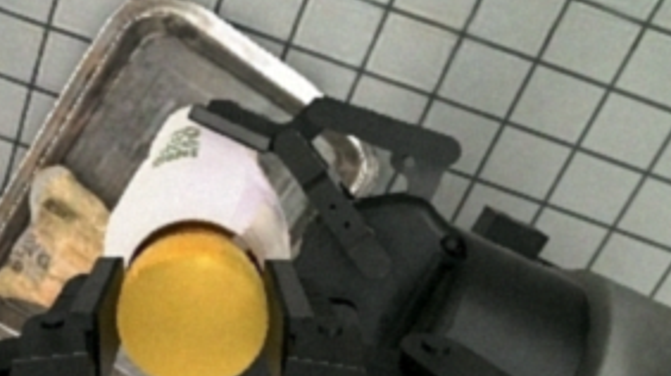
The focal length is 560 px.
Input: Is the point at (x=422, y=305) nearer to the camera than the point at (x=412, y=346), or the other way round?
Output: the point at (x=412, y=346)
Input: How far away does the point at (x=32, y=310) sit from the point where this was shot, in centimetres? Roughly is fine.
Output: 35 cm
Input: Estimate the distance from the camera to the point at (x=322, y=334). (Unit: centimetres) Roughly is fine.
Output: 11 cm
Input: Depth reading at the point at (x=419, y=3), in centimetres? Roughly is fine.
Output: 36 cm
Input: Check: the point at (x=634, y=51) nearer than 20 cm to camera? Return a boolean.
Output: false
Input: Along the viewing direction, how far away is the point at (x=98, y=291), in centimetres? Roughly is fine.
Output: 12 cm
